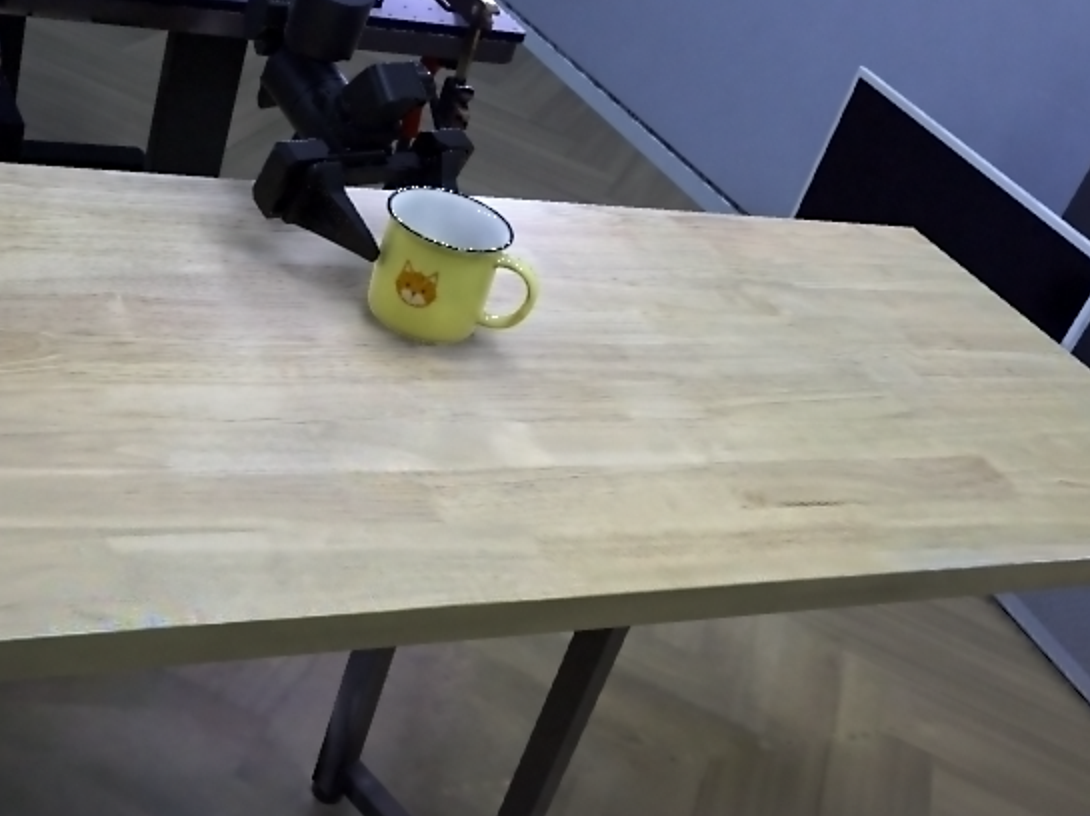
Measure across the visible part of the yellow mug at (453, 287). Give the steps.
Physical size: about 11.7 cm
Edge pixels: (442, 343), (472, 198)
Apparent size = sqrt((472 - 442)^2 + (343 - 198)^2) = 148 px
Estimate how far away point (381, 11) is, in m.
1.411
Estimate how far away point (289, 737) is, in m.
1.596
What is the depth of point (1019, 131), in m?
2.508
